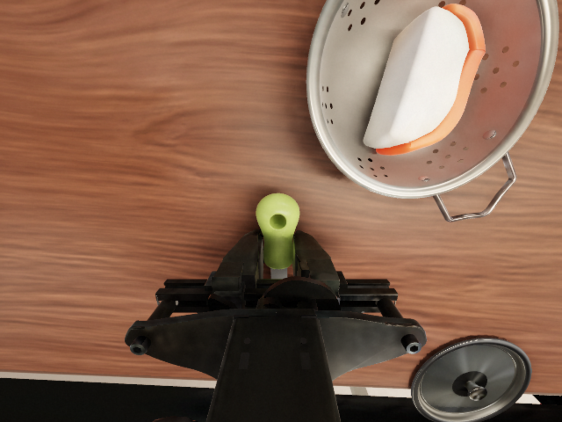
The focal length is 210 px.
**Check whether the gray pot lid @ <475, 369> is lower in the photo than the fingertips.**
Yep.

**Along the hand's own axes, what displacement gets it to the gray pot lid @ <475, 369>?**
Right 0.161 m, down 0.115 m, forward 0.006 m.

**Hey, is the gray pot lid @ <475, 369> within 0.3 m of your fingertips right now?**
Yep.

